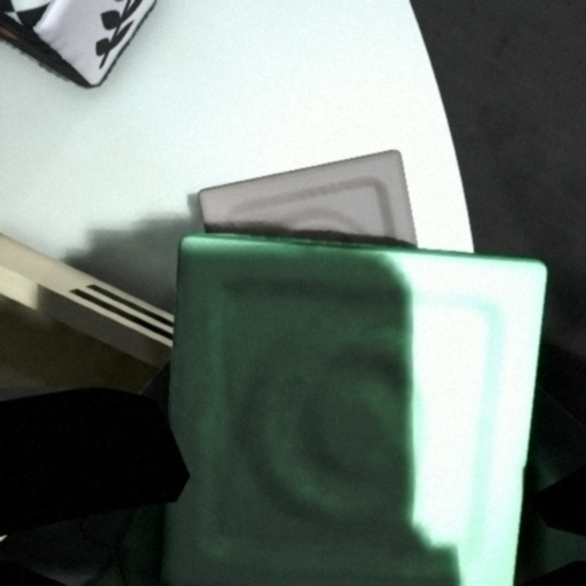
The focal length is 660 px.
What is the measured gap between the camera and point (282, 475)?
97 mm

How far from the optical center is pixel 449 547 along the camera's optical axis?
9.9 centimetres

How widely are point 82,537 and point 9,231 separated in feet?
0.733

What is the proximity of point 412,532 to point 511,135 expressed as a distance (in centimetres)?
96.4

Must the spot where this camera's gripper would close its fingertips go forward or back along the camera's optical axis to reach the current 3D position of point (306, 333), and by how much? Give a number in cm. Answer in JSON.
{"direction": "back", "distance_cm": 3.3}

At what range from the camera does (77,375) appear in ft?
0.914

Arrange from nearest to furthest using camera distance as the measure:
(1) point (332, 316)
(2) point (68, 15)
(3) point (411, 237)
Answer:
(1) point (332, 316) < (3) point (411, 237) < (2) point (68, 15)

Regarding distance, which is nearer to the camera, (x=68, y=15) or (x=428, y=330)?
(x=428, y=330)

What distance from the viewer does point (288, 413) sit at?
3.83 inches

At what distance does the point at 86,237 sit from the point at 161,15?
0.096 metres

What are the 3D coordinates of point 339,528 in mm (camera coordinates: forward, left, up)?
(99, -7, -35)

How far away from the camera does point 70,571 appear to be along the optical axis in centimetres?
7.6

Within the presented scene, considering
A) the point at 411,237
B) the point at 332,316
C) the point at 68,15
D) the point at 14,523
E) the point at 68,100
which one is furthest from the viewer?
the point at 68,100

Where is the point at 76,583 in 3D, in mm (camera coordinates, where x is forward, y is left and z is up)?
(72, 24, -32)

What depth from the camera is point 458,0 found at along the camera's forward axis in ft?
3.137

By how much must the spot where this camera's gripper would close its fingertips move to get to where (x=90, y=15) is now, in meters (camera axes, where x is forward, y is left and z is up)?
(0.085, 0.072, 0.103)

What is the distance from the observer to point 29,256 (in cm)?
25.8

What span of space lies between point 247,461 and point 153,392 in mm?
22

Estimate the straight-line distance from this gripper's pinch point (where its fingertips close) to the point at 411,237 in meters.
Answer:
0.055

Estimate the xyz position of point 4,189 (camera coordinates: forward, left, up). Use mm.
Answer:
(275, 120, 43)

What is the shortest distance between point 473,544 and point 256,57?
222 mm

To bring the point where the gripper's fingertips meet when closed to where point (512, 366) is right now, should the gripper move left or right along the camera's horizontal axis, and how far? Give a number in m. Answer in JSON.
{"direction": "right", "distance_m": 0.025}

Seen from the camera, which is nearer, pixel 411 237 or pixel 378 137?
pixel 411 237

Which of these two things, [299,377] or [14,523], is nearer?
[14,523]

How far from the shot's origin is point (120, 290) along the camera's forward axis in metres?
0.279

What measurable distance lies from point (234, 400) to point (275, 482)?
1.4 cm

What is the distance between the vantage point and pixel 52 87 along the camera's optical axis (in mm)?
271
